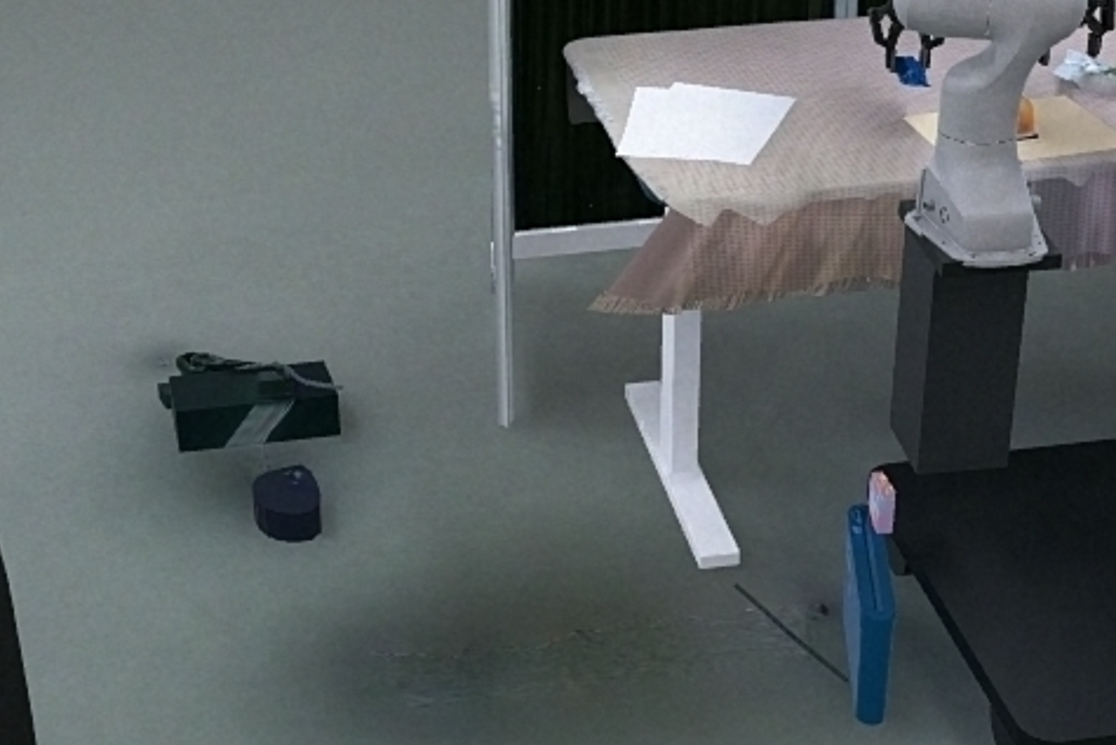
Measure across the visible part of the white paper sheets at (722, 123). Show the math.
Real span ≈ 24.2 cm
Endpoints: (627, 117), (775, 127)
Apparent span = √((775 - 627)² + (127 - 117)²) = 148 px
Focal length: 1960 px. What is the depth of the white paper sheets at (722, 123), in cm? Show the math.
Distance = focal length · real span / apparent span = 1960 · 24.2 / 148 = 320.5 cm
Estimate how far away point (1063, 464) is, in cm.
332.3
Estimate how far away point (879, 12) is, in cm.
315.4
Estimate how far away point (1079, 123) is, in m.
3.164
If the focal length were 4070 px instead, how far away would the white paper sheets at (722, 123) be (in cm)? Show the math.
Distance = focal length · real span / apparent span = 4070 · 24.2 / 148 = 665.5 cm
